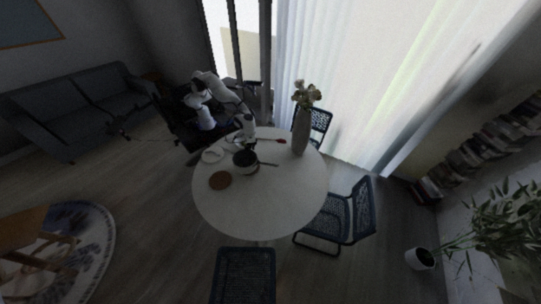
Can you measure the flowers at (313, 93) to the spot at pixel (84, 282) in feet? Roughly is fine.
8 feet
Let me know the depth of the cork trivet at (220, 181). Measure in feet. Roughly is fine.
4 feet
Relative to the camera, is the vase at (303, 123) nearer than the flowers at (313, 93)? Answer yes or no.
No
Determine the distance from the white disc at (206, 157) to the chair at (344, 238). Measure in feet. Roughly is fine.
4 feet
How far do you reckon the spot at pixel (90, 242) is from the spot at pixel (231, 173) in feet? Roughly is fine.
6 feet
